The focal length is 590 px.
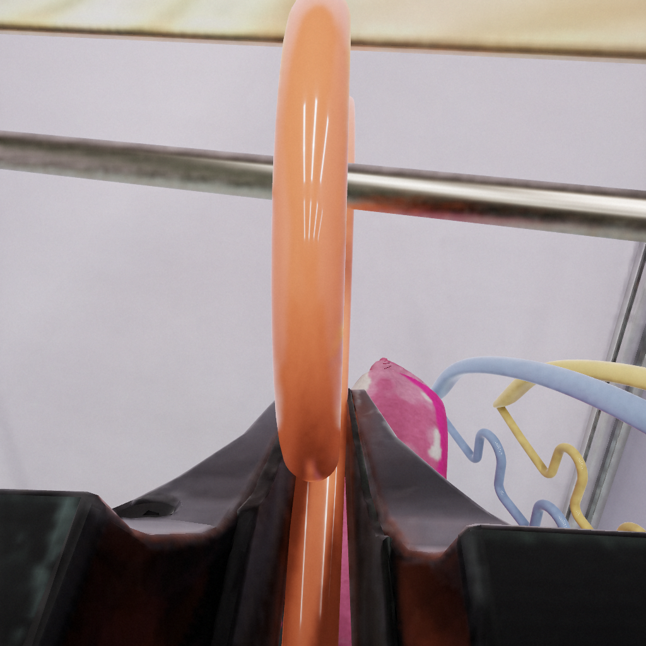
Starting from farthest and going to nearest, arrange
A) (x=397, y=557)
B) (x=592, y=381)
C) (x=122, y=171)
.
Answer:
1. (x=592, y=381)
2. (x=122, y=171)
3. (x=397, y=557)

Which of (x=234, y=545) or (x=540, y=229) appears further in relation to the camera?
(x=540, y=229)

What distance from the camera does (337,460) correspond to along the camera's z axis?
0.070 m

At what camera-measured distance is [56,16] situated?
12.4cm

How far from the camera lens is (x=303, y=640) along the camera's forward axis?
0.367 ft

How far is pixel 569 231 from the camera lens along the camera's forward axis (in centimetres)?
11.5

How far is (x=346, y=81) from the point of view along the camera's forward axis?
0.180 ft

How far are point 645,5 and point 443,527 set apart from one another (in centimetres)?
8.7

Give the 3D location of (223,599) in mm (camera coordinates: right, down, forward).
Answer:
(-11, 30, 65)

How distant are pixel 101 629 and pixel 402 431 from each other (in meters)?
0.197

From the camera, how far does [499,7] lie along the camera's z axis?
0.329 feet

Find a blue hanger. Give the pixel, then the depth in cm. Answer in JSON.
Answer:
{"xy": [628, 409], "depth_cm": 19.3}

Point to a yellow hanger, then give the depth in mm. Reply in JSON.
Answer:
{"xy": [516, 384], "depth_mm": 312}

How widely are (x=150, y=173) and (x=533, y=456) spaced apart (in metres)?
0.255

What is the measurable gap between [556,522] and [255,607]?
0.202m

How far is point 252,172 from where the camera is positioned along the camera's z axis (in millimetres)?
128

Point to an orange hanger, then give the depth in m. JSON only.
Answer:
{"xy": [317, 268], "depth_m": 0.051}

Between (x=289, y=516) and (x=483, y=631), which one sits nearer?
(x=483, y=631)

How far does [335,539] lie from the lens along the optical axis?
4.71 inches

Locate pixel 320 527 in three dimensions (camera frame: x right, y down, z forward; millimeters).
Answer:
(0, 41, 120)
